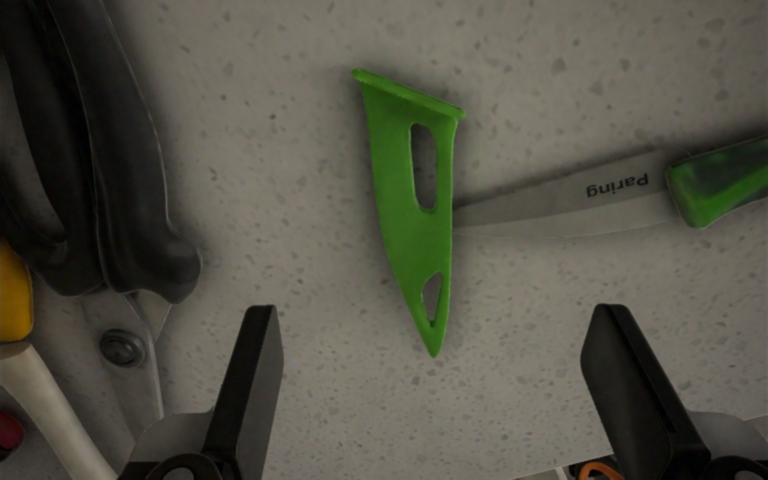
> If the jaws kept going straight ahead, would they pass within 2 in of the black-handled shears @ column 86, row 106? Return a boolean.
False
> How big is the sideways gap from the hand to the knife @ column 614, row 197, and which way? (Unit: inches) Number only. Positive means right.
2.6
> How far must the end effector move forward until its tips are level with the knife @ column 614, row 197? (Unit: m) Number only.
0.053
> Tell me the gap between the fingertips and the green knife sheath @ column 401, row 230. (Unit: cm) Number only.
5.0
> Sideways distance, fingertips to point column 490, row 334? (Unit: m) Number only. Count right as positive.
0.031
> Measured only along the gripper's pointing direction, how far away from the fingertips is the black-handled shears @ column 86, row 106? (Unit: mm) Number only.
55
